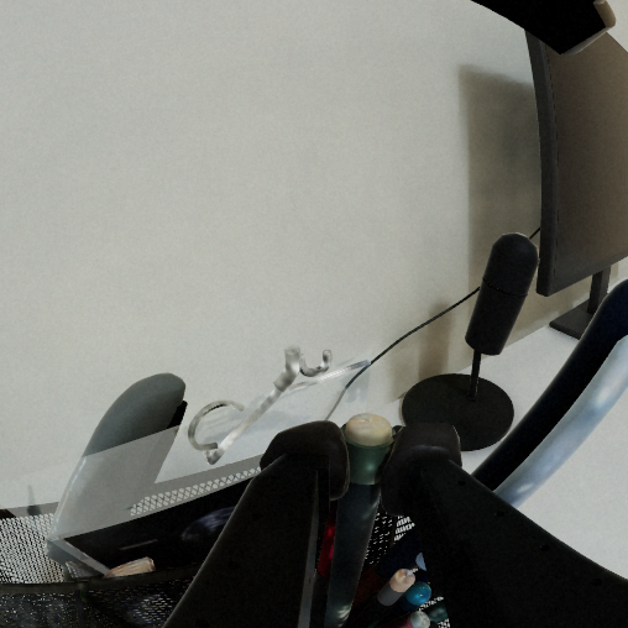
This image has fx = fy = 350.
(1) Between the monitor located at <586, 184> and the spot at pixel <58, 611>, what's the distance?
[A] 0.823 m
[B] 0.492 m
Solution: B
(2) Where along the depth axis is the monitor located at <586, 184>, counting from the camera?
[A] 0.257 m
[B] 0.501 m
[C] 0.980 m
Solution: A
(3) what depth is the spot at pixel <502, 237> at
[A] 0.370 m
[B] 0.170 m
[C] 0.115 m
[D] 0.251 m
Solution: D
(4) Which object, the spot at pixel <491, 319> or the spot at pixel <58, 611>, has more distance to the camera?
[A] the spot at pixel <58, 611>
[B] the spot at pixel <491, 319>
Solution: B
